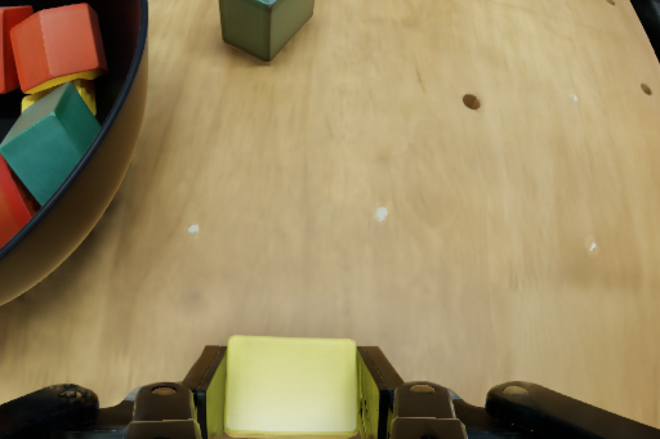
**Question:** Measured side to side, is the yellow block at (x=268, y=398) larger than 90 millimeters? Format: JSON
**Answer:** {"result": false}

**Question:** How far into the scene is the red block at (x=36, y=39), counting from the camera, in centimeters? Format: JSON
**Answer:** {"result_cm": 15.0}

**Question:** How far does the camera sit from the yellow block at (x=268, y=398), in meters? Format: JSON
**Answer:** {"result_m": 0.123}

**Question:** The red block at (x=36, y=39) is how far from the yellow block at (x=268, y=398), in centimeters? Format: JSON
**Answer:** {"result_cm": 15.2}

